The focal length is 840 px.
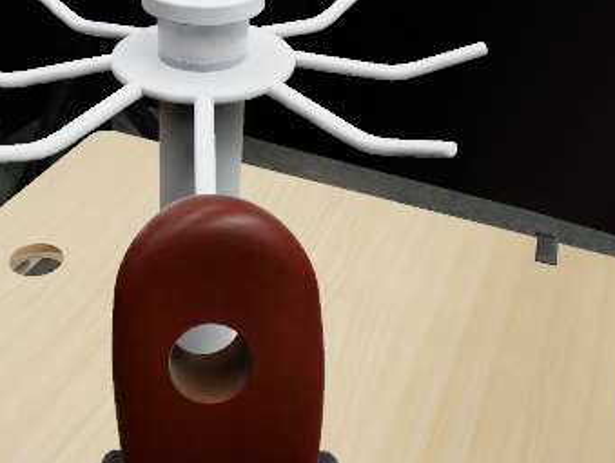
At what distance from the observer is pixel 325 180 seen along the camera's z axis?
2103 mm

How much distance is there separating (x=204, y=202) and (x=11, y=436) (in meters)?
0.569

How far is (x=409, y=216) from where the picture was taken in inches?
34.53

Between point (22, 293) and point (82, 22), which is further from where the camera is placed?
point (22, 293)

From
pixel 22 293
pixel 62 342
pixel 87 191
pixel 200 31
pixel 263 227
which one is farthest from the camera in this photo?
pixel 87 191

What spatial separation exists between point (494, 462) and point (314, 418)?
1.850 feet

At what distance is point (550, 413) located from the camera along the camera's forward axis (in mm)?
674

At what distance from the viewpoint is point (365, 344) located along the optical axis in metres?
0.717

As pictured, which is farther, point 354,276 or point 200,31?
point 354,276

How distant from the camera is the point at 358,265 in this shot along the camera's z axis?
803 millimetres

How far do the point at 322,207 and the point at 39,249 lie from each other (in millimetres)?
289

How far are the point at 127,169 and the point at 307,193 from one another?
0.198 m

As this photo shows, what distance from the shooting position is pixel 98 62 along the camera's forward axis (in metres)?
0.172

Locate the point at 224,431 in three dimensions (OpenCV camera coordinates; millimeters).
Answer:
(-10, 23, 96)

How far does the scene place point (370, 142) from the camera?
6.22 inches

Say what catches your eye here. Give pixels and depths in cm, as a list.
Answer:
- white hook stand (187, 42): 16.5 cm

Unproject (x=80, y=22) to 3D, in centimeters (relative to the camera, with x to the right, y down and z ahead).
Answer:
(-5.5, -5.0, 19.7)

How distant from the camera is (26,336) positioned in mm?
685
